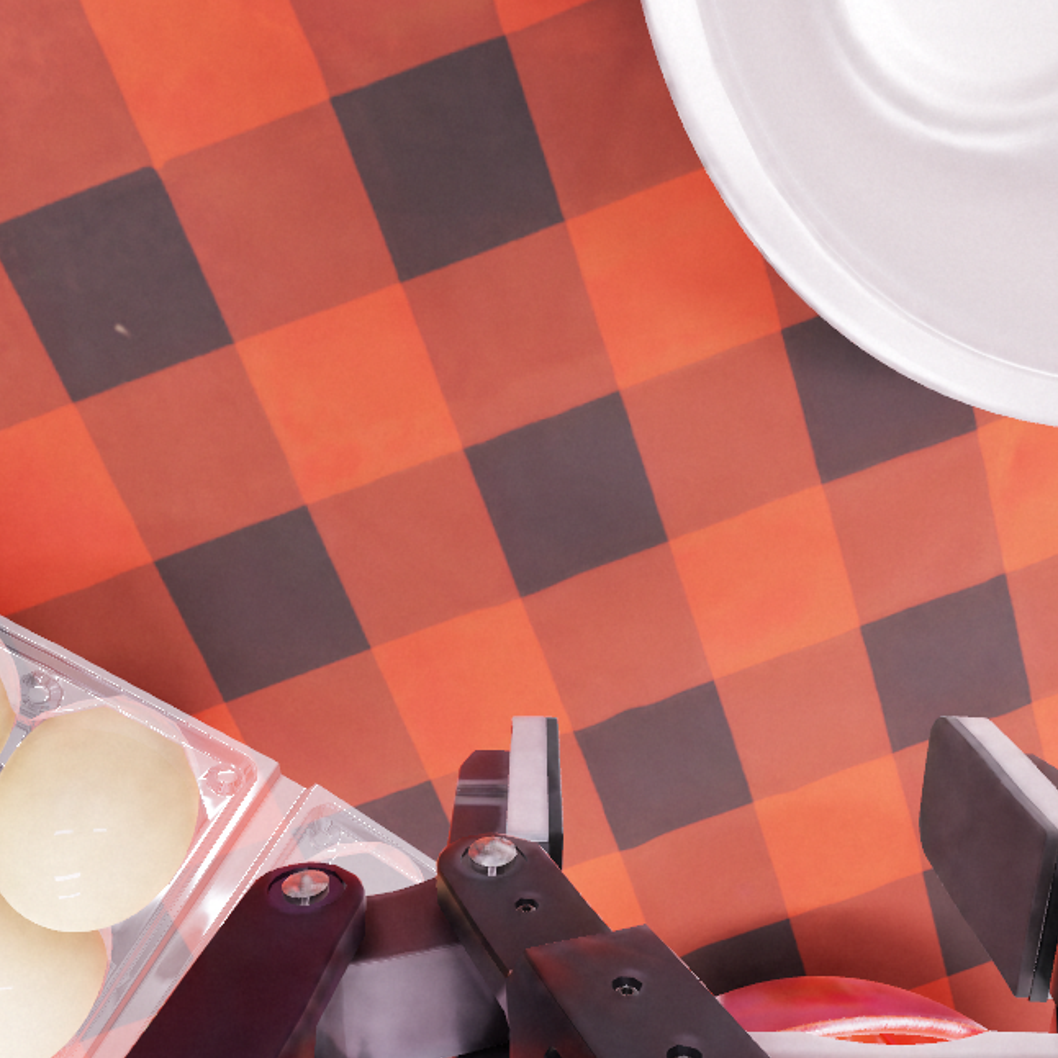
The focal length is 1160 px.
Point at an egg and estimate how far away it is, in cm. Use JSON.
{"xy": [99, 829], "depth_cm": 23.9}
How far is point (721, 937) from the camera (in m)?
0.34
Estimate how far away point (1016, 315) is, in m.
0.23
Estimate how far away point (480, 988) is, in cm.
12.0
